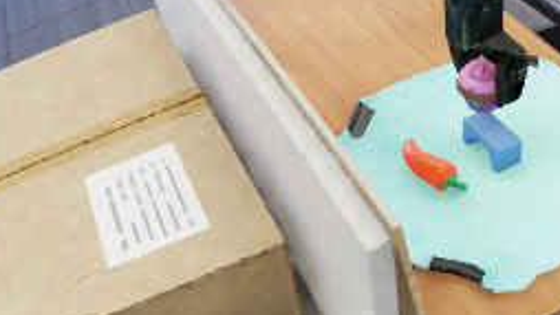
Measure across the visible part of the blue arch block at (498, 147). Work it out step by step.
Real size ≈ 6.7 cm
Edge pixels: (466, 117), (517, 164)
Size in pixels = sqrt((517 - 466)^2 + (164 - 117)^2) = 69 px
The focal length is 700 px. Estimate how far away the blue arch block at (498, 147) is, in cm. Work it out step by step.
Depth = focal length * real size / size in pixels = 700 * 6.7 / 69 = 68.0 cm
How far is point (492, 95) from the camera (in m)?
0.587
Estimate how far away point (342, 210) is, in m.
0.445
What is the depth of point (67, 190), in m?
0.707
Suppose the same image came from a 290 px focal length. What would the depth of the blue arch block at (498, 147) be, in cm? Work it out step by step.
Depth = focal length * real size / size in pixels = 290 * 6.7 / 69 = 28.2 cm
